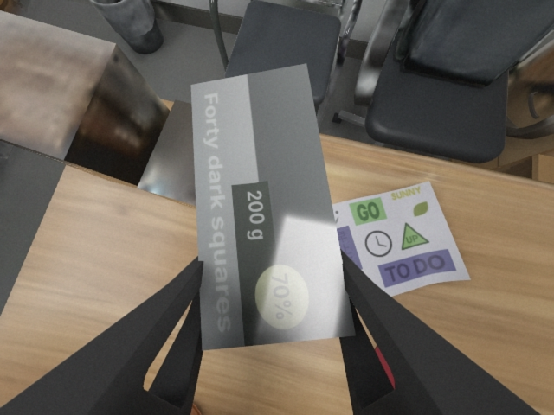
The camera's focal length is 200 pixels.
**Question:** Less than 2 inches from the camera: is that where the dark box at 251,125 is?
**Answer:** No.

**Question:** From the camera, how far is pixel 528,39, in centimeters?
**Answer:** 55.6 centimeters.

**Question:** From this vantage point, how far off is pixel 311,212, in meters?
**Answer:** 0.091 meters.

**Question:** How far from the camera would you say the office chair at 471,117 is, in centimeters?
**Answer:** 67.7 centimeters.

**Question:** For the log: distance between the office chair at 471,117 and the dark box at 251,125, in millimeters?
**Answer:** 931 millimeters.

